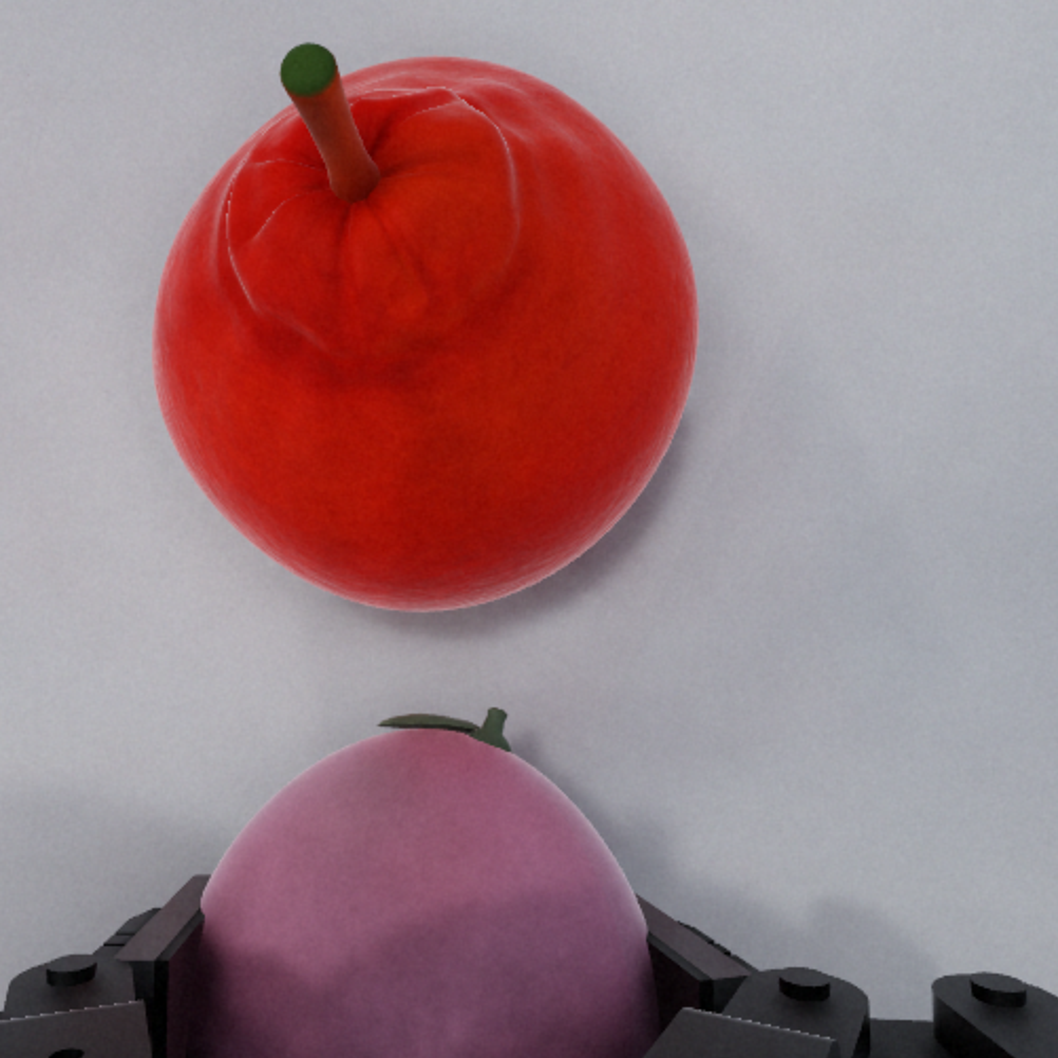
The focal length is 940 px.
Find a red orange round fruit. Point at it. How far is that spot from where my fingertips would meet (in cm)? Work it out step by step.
Where the fingertips would meet: pixel (413, 951), depth ≈ 13.9 cm
Red orange round fruit: pixel (336, 328), depth ≈ 10.5 cm
Ahead = object depth - fingertip depth = 10.5 - 13.9 = -3.4 cm
Right of the fingertips ≈ -0.7 cm
Down from the fingertips ≈ -8.5 cm
Distance = sqrt(ahead^2 + right^2 + down^2) = sqrt((-3.4)^2 + (-0.7)^2 + (-8.5)^2) = 9.2 cm
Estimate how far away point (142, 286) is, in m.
0.182
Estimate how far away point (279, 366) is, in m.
0.114
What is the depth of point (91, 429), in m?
0.180
